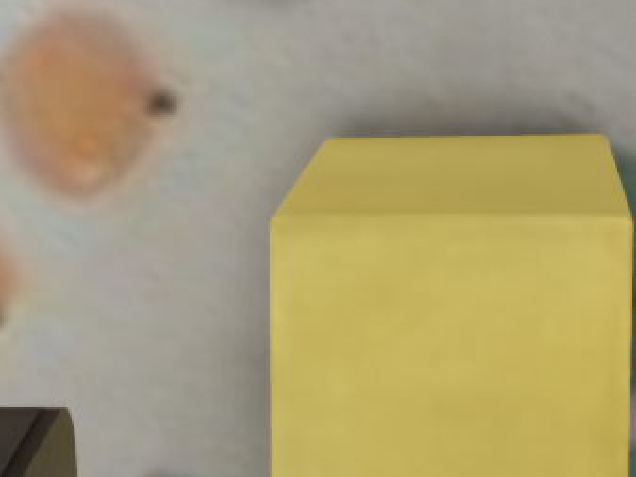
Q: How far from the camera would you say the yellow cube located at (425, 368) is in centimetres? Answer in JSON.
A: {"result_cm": 17.9}
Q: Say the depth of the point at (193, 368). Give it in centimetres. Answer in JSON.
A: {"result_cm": 21.8}
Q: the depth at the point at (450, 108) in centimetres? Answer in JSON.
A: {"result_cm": 20.7}
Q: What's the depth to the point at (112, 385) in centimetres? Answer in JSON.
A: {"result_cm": 21.9}
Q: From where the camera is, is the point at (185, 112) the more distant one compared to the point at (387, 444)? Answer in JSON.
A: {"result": true}
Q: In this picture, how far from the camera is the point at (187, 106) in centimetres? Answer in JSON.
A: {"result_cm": 20.9}
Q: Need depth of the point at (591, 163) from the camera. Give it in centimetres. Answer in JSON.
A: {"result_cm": 19.3}
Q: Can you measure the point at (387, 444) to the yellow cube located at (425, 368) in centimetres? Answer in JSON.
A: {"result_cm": 0.8}
